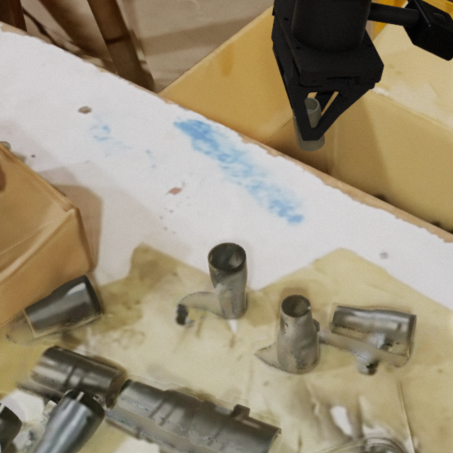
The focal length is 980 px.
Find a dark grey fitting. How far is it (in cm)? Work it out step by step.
Position in the image: (233, 297)
Edges: (212, 282), (247, 277)
Size in pixels = √((247 - 212)² + (282 - 277)²) = 35 px
Actual size ≈ 2.1 cm
Distance = focal length · actual size / size in pixels = 980 · 2.1 / 35 = 58.8 cm
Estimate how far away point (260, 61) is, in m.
1.086
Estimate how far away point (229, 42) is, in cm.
105.3
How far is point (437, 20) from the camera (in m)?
0.770
